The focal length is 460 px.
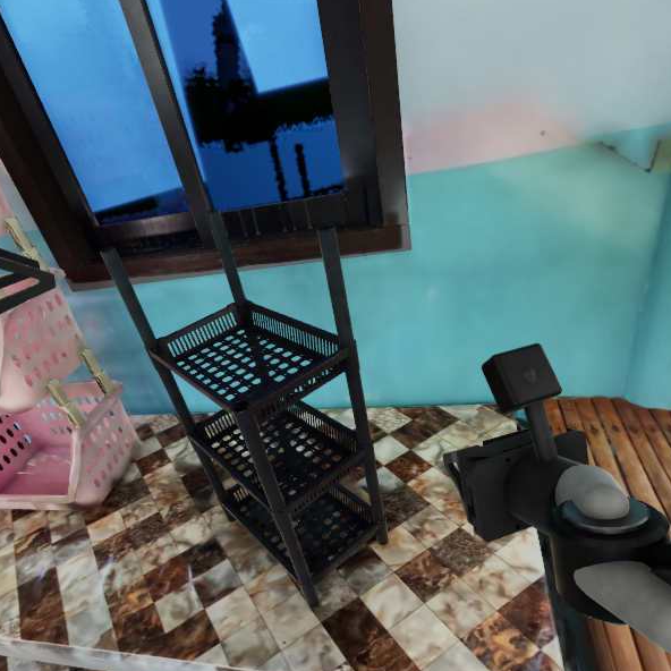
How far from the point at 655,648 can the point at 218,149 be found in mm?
967

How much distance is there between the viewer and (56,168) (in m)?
0.961

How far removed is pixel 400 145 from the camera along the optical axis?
0.783 m

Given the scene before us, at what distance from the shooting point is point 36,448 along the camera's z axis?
3.576 feet

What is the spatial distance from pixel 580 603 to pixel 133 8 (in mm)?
931

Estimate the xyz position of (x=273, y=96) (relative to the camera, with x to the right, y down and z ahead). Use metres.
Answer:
(-0.101, -0.361, 0.810)

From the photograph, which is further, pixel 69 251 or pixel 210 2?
pixel 69 251

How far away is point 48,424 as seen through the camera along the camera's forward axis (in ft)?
3.544

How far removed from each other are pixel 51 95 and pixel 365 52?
0.583 meters

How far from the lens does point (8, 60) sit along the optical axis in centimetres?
88.3

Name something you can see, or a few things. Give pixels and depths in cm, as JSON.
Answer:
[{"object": "pink basket", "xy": [54, 482], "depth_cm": 97.3}]

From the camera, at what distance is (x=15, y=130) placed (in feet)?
2.943

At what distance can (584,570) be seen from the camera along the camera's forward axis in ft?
0.757

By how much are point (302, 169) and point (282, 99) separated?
4.08 inches

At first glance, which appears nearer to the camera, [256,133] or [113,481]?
[256,133]

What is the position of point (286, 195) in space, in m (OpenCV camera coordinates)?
(-0.091, -0.232, 0.878)

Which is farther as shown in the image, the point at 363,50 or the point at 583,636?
the point at 363,50

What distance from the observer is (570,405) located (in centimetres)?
91.8
